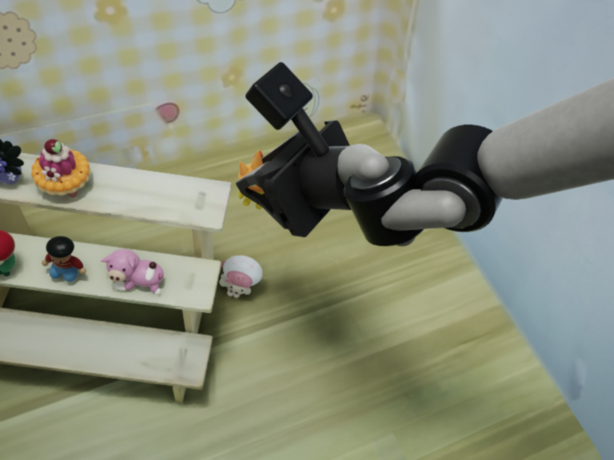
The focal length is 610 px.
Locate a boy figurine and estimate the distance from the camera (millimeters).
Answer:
(66, 266), 636 millimeters

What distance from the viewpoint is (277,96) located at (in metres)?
0.509

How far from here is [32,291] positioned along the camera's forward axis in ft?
2.492

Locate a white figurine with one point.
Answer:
(235, 268)

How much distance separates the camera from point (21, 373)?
0.701m

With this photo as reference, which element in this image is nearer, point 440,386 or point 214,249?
point 440,386

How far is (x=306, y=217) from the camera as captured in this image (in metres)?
0.558

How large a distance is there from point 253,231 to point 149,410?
0.273 metres

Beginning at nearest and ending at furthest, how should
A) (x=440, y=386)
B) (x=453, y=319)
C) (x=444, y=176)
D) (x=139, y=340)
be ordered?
(x=444, y=176) < (x=139, y=340) < (x=440, y=386) < (x=453, y=319)

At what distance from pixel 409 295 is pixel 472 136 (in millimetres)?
396

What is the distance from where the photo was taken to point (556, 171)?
1.255 ft

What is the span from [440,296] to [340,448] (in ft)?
0.805

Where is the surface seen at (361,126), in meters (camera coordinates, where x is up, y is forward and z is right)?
(0.165, 0.976, 0.087)

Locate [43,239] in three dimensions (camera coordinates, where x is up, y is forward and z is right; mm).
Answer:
(-10, 679, -292)

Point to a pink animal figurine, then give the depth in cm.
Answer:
[136, 273], 64.2 cm

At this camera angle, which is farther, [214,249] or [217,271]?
[214,249]

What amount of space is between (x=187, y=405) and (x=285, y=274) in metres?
0.209

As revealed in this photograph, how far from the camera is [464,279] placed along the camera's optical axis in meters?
0.832

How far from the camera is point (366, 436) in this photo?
0.700 m

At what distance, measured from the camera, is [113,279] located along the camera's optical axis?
636 millimetres
